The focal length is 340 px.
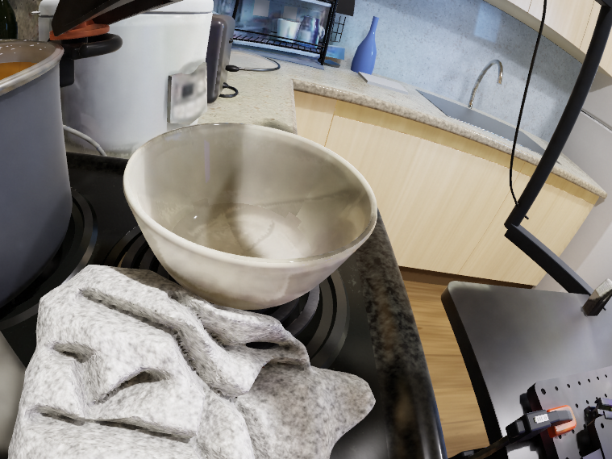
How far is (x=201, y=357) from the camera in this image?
0.147 meters

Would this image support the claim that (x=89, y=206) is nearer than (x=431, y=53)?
Yes

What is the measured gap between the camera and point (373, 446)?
0.176 m

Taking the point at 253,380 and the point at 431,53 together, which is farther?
the point at 431,53

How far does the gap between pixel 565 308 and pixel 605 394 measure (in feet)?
0.563

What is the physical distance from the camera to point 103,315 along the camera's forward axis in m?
0.135

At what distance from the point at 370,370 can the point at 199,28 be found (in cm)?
43.3

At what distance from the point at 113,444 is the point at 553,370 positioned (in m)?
0.431

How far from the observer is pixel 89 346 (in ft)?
0.380

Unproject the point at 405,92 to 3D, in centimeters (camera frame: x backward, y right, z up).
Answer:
(-131.3, 43.2, 57.4)

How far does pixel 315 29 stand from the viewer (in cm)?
129.1

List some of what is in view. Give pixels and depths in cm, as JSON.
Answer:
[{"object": "speckled cloth", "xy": [126, 429], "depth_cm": 11.2}, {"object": "cream ceramic bowl", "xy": [303, 209], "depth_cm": 26.9}]

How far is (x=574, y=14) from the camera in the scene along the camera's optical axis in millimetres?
1057

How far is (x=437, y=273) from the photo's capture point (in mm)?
1706

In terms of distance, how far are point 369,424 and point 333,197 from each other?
161mm

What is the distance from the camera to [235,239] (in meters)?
0.258

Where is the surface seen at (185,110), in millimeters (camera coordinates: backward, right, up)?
(-424, -162, 164)

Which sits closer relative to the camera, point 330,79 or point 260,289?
point 260,289
